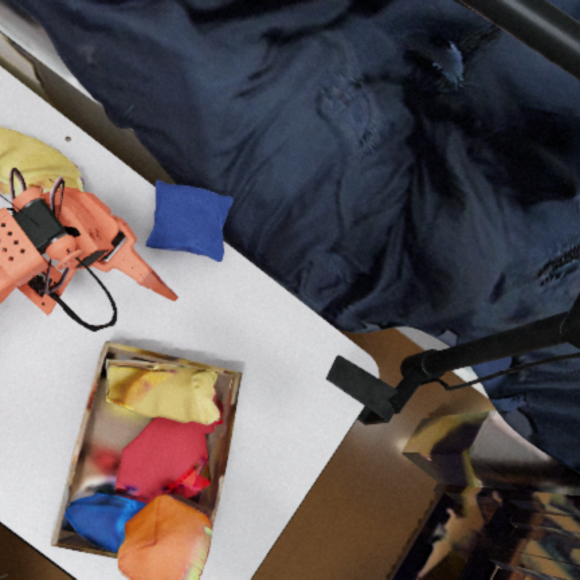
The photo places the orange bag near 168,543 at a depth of 677 mm.
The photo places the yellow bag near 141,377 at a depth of 772 mm.
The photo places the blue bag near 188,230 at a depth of 838 mm.
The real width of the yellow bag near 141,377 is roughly 57 mm.
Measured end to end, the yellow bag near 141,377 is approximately 116 mm.
